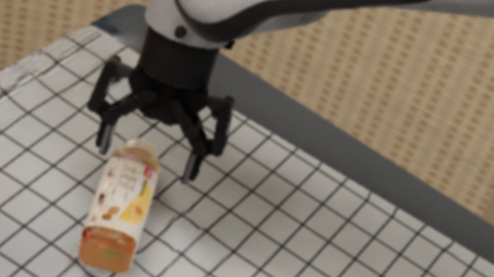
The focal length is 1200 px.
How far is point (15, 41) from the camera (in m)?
2.034
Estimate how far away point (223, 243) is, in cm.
138.0
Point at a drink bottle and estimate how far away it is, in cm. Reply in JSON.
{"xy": [104, 220], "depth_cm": 127.6}
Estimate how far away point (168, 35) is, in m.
1.164
